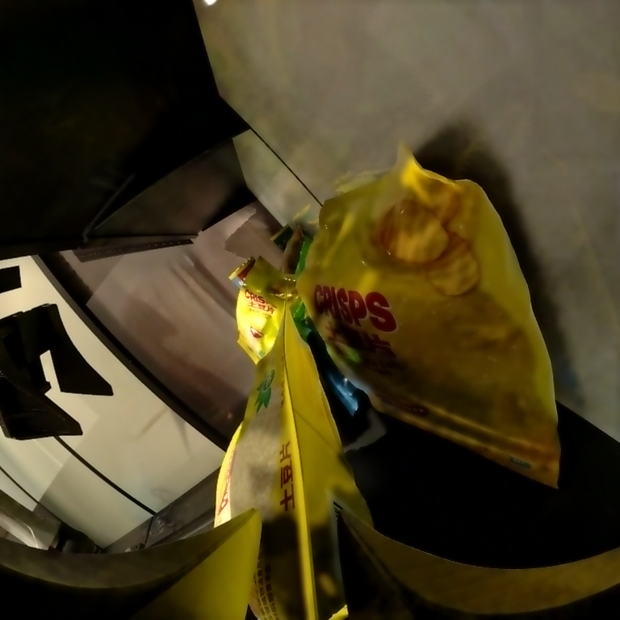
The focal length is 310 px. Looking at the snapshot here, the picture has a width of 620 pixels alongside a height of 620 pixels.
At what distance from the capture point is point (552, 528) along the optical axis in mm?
112

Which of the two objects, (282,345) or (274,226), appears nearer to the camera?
(282,345)

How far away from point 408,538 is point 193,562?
212 mm

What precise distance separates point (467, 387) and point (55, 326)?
0.37m

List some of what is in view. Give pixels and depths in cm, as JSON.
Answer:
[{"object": "yellow snack bag", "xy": [372, 281], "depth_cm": 14.4}]

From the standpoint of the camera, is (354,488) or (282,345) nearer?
(354,488)

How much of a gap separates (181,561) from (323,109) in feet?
0.73

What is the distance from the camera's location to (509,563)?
0.12 metres

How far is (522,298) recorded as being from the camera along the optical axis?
0.11 m

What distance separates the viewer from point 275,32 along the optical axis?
0.13 metres

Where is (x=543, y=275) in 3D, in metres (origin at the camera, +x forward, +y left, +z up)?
(0.115, -0.108, 0.016)

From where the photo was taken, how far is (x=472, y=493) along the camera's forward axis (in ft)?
0.58

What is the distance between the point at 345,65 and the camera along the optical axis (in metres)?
0.12

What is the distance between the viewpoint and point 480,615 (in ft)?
0.04

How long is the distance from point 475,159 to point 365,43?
66 millimetres

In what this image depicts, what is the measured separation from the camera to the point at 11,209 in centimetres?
17.6

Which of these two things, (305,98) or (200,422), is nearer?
(305,98)

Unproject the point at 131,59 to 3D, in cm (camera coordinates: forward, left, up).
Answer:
(16.0, 14.2, 19.9)
